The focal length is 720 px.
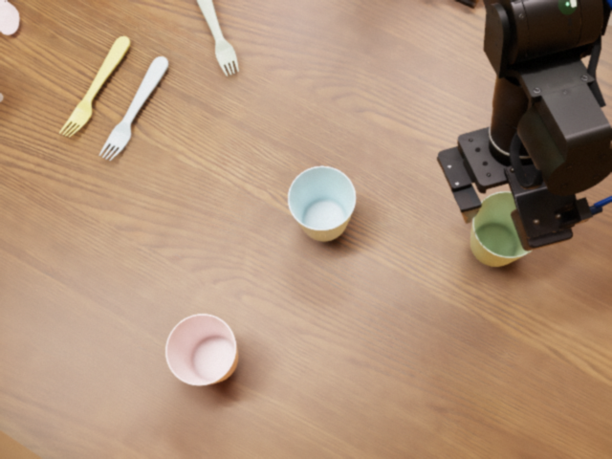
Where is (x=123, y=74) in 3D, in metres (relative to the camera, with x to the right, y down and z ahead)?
(-0.243, -0.207, 0.965)

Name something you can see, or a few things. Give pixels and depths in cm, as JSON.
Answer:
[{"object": "pink cup", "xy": [213, 360], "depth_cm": 84.6}, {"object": "yellow fork", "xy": [78, 116], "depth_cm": 94.7}]

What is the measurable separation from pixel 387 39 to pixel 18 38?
0.502 meters

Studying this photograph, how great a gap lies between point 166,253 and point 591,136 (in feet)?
1.748

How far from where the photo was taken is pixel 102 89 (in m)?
0.961

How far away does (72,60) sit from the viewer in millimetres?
976

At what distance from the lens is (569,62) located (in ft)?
1.850

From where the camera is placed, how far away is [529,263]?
0.860 metres

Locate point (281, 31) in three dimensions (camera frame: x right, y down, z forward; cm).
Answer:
(-3.3, -26.6, 97.0)

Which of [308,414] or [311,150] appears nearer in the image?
[308,414]

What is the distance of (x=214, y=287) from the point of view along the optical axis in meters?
0.874

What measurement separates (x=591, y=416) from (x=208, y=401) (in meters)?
0.431

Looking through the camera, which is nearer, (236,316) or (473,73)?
(236,316)

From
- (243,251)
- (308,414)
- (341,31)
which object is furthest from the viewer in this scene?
(341,31)

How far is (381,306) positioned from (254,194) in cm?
20.9

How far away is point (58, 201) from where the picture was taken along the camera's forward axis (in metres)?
0.918

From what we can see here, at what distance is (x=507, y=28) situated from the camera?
0.534 metres

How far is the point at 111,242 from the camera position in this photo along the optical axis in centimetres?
89.8
